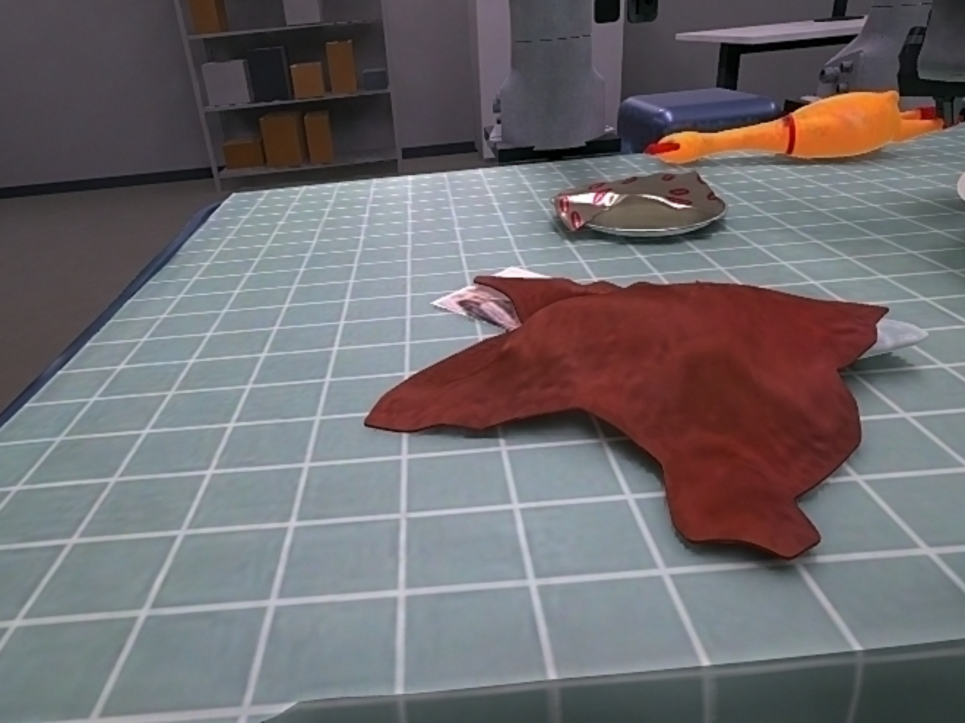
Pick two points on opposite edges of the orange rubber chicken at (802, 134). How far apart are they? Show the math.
True size ~ 5.6 cm
Edges: (798, 109), (807, 157)
Apparent size = sqrt((807 - 798)**2 + (157 - 109)**2) = 49 px
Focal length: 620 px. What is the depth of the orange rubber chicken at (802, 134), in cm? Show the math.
Distance from the camera = focal length * true size / apparent size = 620 * 5.6 / 49 = 70.9 cm
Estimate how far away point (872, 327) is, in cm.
31.2
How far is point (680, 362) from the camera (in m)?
0.29
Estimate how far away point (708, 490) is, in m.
0.24
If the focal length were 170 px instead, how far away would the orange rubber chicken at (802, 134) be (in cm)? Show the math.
Distance from the camera = focal length * true size / apparent size = 170 * 5.6 / 49 = 19.4 cm
